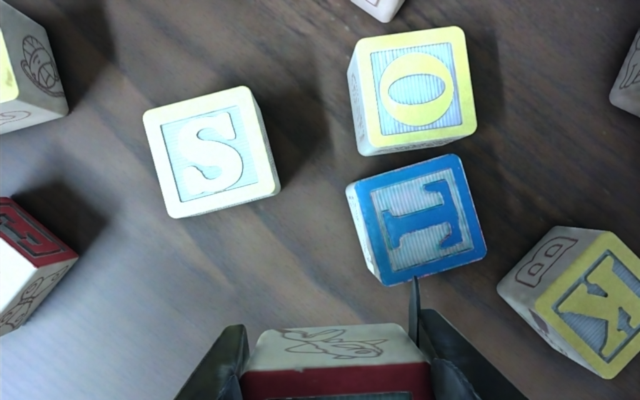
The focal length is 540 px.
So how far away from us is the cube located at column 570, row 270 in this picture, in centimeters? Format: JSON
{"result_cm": 14.7}

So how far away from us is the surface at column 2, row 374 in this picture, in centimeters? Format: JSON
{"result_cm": 17.3}

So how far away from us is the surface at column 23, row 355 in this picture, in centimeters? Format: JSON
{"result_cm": 17.3}

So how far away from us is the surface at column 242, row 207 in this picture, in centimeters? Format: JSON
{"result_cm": 17.5}

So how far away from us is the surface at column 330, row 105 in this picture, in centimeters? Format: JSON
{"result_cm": 17.5}

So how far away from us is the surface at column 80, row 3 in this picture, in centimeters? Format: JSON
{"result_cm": 17.3}

